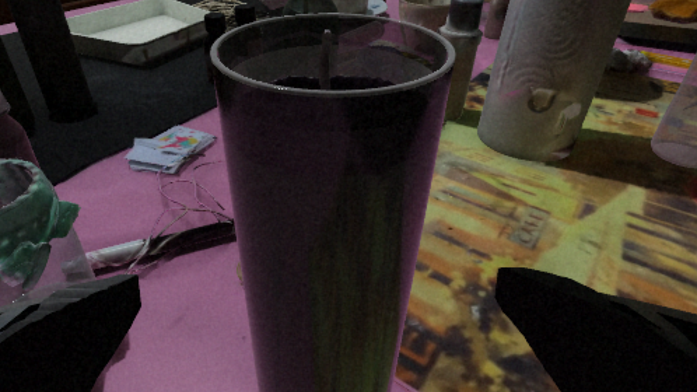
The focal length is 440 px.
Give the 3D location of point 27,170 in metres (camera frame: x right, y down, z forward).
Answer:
(-0.134, -0.011, 0.172)

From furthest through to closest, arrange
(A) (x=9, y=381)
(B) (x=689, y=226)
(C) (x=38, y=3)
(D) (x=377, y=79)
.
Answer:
(C) (x=38, y=3)
(B) (x=689, y=226)
(D) (x=377, y=79)
(A) (x=9, y=381)

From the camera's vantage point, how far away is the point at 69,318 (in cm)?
6.7

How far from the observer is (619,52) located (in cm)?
48.2

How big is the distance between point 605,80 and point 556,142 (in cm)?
19.9

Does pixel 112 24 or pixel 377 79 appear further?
pixel 112 24

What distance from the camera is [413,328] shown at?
0.21 meters

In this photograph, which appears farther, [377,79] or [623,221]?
[623,221]

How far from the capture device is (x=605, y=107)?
1.374ft

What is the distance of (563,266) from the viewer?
250 mm

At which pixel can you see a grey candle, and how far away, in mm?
[42, 21], 325 mm

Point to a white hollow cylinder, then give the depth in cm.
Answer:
(581, 23), 28.0 cm

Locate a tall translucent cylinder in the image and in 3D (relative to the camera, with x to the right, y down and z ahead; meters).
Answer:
(308, 161), at (-0.006, -0.005, 0.067)

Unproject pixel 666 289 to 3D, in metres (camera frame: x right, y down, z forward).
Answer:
(0.163, 0.048, 0.241)

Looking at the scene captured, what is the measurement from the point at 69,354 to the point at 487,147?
32.8cm

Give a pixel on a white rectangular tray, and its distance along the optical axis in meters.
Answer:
(153, 41), 0.453 meters

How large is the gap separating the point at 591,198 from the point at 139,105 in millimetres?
369

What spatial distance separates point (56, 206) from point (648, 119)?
448mm

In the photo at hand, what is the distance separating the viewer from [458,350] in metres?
0.20

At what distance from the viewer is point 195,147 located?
0.32m

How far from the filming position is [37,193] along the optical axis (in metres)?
0.16

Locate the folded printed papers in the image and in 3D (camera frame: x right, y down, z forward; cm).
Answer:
(156, 147), at (-14.6, -3.6, 32.0)
